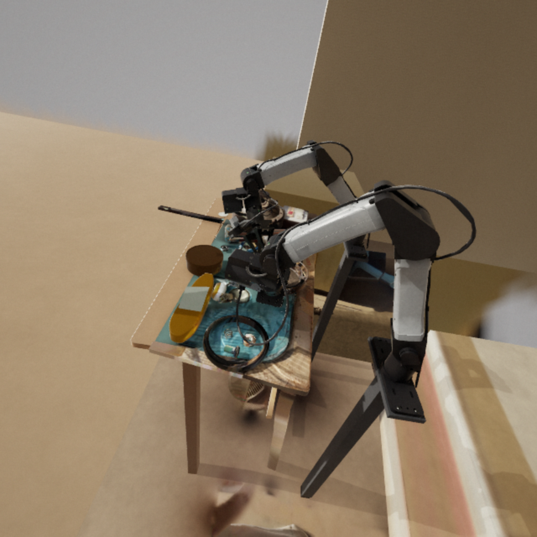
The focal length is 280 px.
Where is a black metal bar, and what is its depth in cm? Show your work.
Pixel: (161, 208)
Edge pixels: (157, 207), (223, 221)
Span in pixels = √((223 - 157)² + (221 - 207)²) = 67 px
True span ≈ 27.6 cm
Distance from the camera = focal length · true span / span in pixels = 280 · 27.6 / 67 = 115.3 cm
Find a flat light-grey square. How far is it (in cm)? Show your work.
Pixel: (192, 300)
Edge pixels: (183, 293), (204, 301)
Span in pixels = √((204 - 183)² + (301 - 293)²) = 22 px
True span ≈ 5.9 cm
Distance from the camera = focal length · true span / span in pixels = 280 · 5.9 / 22 = 75.1 cm
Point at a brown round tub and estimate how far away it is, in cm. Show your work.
Pixel: (195, 258)
Edge pixels: (186, 260), (222, 260)
Span in pixels = 222 - 186 = 36 px
True span ≈ 10.9 cm
Distance from the camera = focal length · true span / span in pixels = 280 · 10.9 / 36 = 84.8 cm
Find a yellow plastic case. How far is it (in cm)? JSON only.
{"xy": [187, 322], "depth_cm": 67.6}
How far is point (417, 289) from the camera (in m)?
0.506
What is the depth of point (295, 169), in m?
0.885
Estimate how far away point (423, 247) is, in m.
0.441
